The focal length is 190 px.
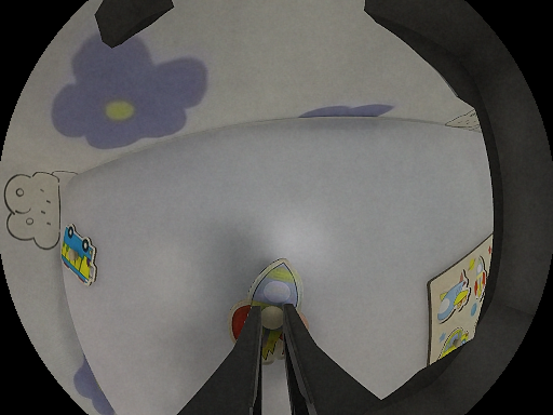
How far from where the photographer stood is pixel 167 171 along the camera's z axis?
158 mm

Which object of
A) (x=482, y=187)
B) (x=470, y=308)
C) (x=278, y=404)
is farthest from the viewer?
(x=482, y=187)

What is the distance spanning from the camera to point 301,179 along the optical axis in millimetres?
163

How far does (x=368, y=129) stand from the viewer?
0.594 feet

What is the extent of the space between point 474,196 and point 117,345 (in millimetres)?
496

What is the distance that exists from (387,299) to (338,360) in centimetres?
7.2

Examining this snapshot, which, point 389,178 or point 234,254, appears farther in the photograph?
point 389,178

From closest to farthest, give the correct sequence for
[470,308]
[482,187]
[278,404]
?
[278,404], [470,308], [482,187]

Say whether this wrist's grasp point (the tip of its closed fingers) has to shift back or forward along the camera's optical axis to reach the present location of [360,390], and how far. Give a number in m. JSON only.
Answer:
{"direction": "back", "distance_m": 0.060}

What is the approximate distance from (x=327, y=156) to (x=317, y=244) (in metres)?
0.081

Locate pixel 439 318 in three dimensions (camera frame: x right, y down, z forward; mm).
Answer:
(186, 127, 139)

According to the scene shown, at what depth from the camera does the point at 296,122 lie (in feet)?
0.577

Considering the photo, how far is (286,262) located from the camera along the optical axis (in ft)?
0.332

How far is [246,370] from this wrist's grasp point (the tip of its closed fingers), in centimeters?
4.8

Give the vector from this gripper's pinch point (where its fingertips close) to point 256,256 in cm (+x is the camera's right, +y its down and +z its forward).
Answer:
(-1.3, -1.6, 5.6)

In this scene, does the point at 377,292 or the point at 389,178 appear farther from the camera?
the point at 389,178

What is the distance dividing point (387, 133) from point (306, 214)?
13.7cm

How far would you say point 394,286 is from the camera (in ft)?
0.486

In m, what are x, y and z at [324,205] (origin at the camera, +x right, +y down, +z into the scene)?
(0.041, -0.001, 0.160)

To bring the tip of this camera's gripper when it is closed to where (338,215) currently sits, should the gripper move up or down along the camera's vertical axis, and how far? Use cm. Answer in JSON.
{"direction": "up", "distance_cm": 4.8}

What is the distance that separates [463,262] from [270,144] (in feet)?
0.880

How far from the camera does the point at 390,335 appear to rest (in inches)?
5.40

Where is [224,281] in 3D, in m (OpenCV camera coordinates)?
(-0.042, 0.059, 0.142)

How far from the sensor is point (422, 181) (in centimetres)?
17.3

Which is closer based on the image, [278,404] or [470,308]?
[278,404]

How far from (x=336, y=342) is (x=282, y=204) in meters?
0.132

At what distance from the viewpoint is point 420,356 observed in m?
0.131
